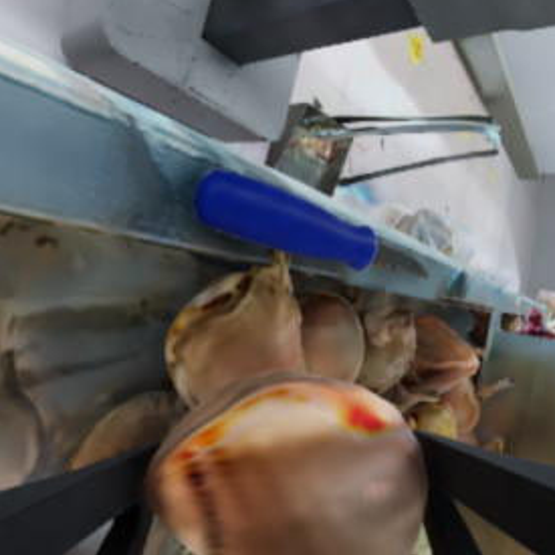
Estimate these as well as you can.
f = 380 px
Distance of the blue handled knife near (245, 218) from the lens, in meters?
0.152 meters
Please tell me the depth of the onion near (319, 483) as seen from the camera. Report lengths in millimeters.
85 millimeters
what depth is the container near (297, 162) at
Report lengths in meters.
1.391 meters
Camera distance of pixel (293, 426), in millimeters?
84 millimeters
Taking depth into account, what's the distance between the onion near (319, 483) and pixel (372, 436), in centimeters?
1.4 centimeters
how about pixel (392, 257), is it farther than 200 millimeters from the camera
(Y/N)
Y
